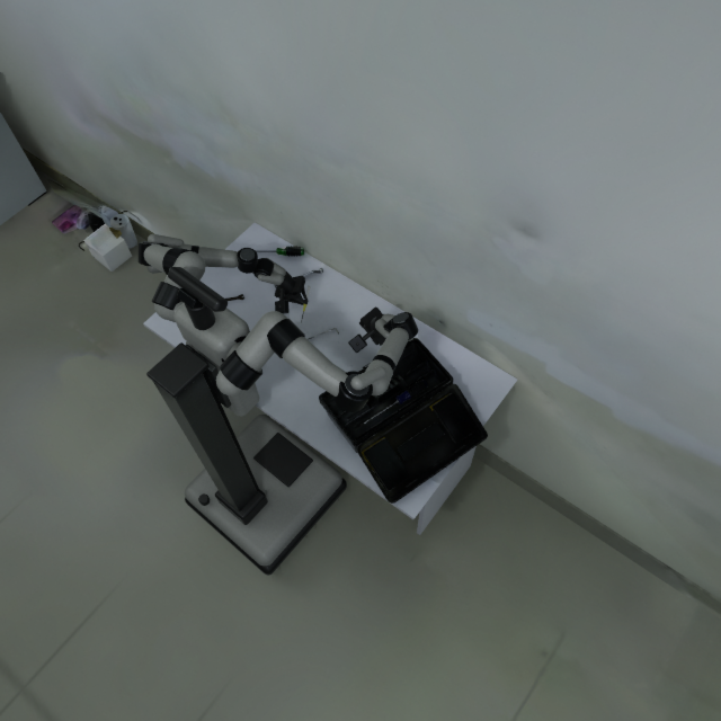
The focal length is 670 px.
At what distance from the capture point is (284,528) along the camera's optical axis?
8.529ft

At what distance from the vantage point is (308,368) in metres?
1.68

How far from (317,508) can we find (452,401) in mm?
837

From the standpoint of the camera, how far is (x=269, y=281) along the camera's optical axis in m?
2.14

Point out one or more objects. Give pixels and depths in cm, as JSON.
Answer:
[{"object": "black toolbox", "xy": [424, 426], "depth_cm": 214.0}]

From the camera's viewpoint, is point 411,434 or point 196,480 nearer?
point 411,434

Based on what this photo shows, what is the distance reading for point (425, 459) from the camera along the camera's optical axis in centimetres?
212.4

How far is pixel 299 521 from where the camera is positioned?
2622mm

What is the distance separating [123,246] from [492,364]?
2146 mm

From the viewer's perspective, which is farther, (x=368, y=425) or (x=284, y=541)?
(x=284, y=541)

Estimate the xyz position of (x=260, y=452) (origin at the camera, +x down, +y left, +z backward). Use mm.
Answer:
(376, 408, -2760)

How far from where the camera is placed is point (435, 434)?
212.6 cm

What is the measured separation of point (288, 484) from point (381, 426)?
768mm

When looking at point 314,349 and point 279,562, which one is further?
point 279,562

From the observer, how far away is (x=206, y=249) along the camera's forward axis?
2091 millimetres

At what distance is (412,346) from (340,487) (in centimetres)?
82.3

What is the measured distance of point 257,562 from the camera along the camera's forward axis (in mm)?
2582

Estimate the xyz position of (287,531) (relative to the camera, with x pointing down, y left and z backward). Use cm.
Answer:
(65.9, 28.0, -259.9)
